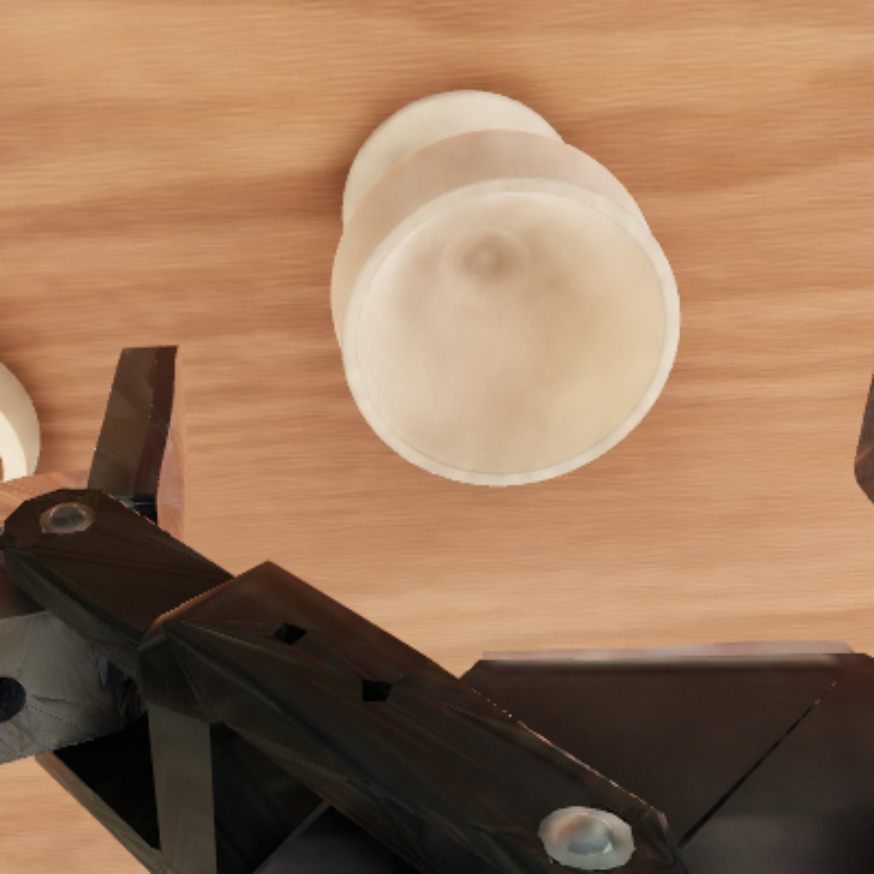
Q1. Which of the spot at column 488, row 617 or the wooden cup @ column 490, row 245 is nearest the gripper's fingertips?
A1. the wooden cup @ column 490, row 245

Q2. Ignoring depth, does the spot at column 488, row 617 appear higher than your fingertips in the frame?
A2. no

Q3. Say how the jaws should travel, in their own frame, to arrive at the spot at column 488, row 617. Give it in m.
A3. right by 0.012 metres; down by 0.089 metres; forward by 0.063 metres

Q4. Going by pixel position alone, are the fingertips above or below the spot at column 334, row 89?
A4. below

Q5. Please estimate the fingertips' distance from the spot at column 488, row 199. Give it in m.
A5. 0.030 metres

